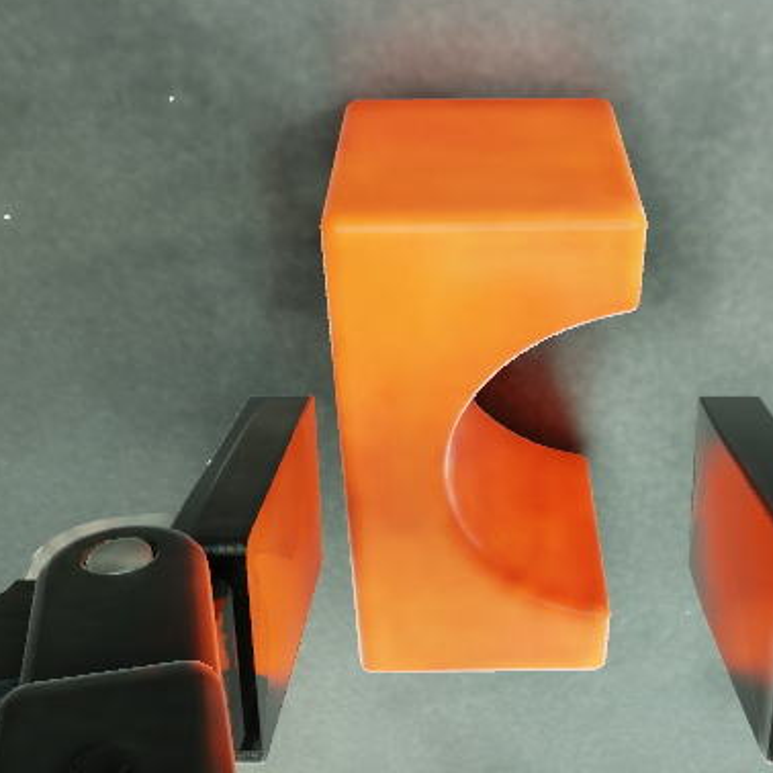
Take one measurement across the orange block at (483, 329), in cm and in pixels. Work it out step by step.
Real span ~ 6.5 cm
Edges: (483, 98), (483, 670)
Span in pixels = 670 - 98 = 572 px
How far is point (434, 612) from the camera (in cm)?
12.7
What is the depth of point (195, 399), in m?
0.15
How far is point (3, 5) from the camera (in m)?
0.12
